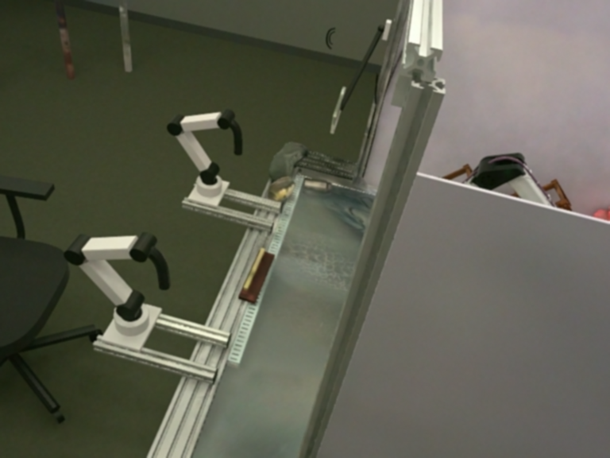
Question: How far away from the viewer does the reddish-brown rectangular block at (248, 295) sit? Answer in a sentence.
Answer: I'd estimate 149 centimetres.

Question: Which is the more faraway one, the spot at pixel (437, 127) or the spot at pixel (452, 301)? Answer in a sentence.
Answer: The spot at pixel (437, 127) is deeper.

Question: Can you tell how far the metallic flask at (325, 186) is from the camera? Tell me briefly.
Answer: 192 centimetres from the camera.

